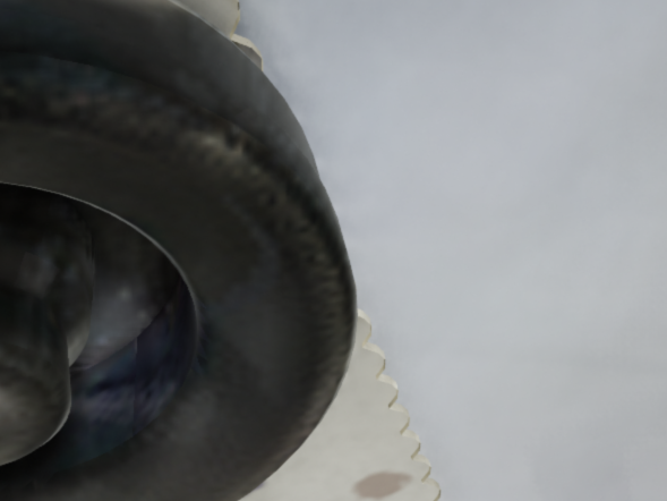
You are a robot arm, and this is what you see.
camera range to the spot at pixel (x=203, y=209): 18 cm.
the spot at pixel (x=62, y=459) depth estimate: 23 cm.
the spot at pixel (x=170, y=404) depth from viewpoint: 22 cm.
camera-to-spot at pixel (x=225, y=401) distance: 22 cm.
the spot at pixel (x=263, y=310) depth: 20 cm.
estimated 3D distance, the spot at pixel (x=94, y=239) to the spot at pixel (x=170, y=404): 3 cm.
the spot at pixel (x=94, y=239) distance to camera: 22 cm.
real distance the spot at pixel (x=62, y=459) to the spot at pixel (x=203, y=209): 7 cm.
